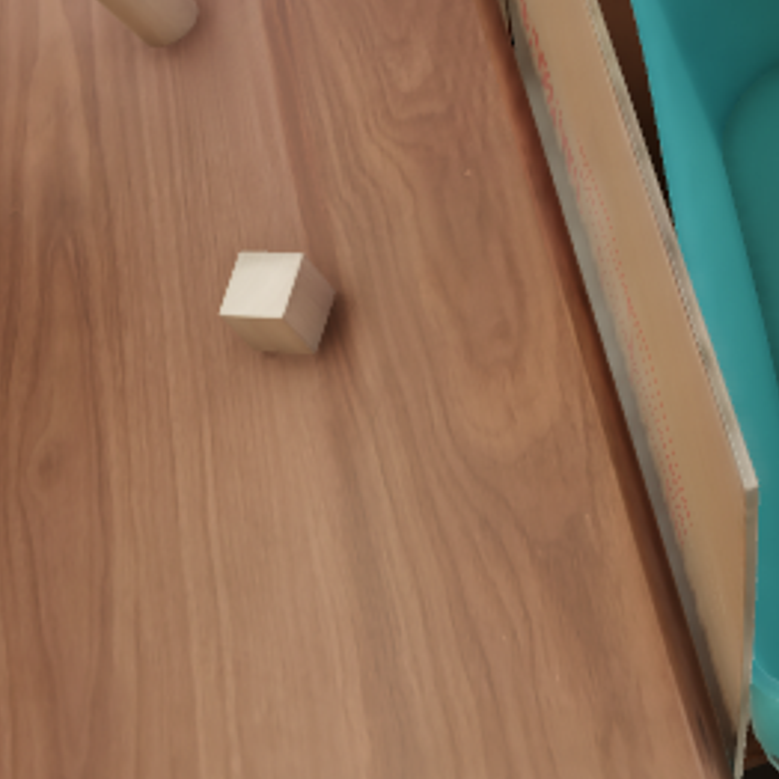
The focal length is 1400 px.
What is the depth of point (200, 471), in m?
0.537
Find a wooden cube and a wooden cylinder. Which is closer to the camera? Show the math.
Wooden cube: pixel (275, 310), depth ~ 52.6 cm
Wooden cylinder: pixel (162, 4), depth ~ 65.3 cm
Comparison: 52.6 < 65.3
Closer to the camera: wooden cube
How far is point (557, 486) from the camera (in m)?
0.487
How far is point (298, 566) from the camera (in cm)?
50.2
